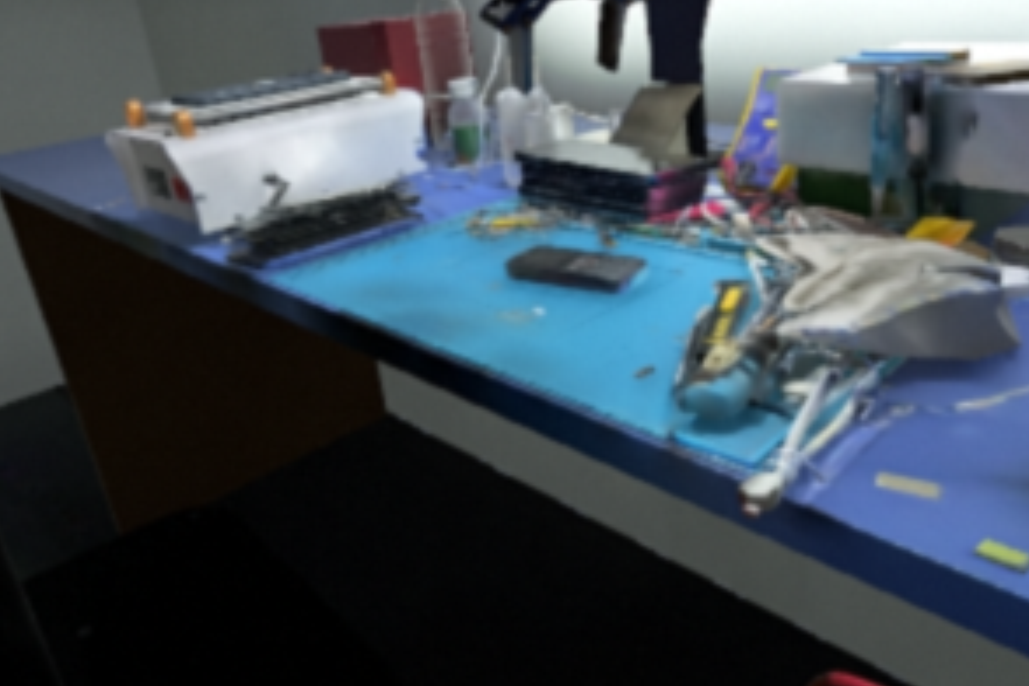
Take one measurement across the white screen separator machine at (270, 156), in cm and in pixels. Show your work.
Real span ≈ 30.7 cm
Edges: (123, 174), (426, 138)
Span in the image = √((426 − 123)² + (174 − 138)²) = 305 px
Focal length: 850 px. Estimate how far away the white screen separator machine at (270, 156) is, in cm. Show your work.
Depth = focal length × real span ÷ span in the image = 850 × 30.7 ÷ 305 = 85.6 cm
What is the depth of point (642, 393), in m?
0.437
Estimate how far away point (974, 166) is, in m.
0.547
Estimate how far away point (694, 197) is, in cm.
70.6
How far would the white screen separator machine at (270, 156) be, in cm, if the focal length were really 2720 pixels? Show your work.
Depth = focal length × real span ÷ span in the image = 2720 × 30.7 ÷ 305 = 273.8 cm
